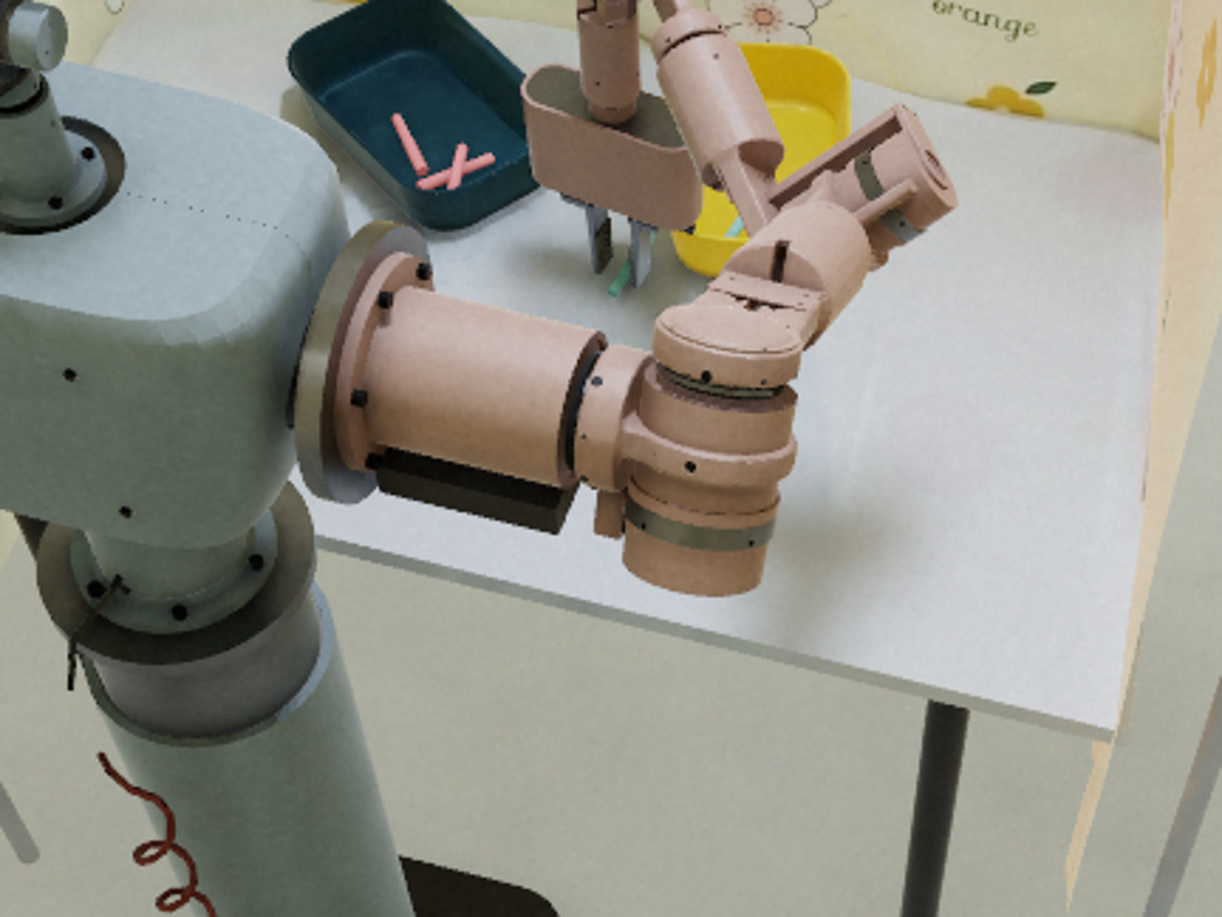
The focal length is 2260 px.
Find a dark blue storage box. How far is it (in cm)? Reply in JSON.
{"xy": [332, 77], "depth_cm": 206.1}
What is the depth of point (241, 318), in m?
1.211
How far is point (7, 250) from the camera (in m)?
1.215
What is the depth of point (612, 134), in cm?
178.4
